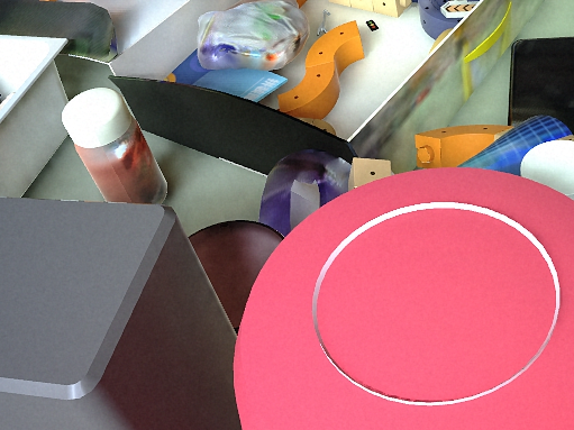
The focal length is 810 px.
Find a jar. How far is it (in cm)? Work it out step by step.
Location: (117, 172)
Edge pixels: (96, 184), (153, 155)
Span in pixels = sqrt((153 - 96)^2 + (184 - 155)^2) = 64 px
Physical span: about 6.3 cm
Depth = focal length * physical span / span in pixels = 810 * 6.3 / 64 = 79.7 cm
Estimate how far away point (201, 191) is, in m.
0.860
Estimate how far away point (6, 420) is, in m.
0.340
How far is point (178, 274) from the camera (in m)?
0.368
